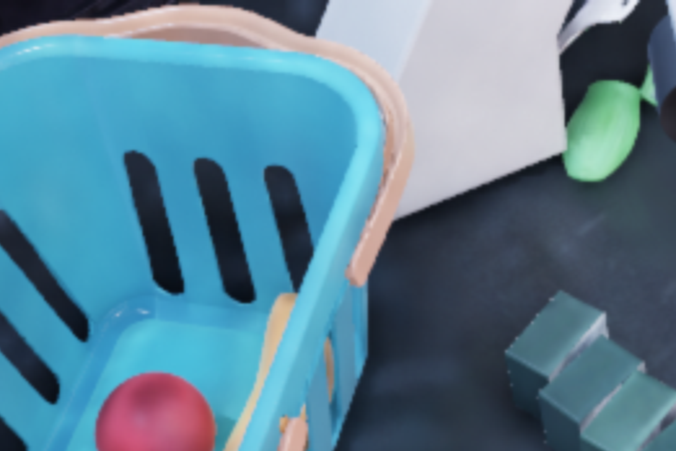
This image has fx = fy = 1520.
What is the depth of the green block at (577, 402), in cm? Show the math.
Physical size ~ 4.8 cm
Opposite edges: (550, 445), (616, 344)
Apparent size = sqrt((616 - 550)**2 + (445 - 344)**2) = 121 px
Depth = focal length * physical size / apparent size = 1520 * 4.8 / 121 = 60.3 cm
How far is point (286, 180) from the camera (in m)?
0.697
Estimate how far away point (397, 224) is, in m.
0.673
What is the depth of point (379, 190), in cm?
52.4
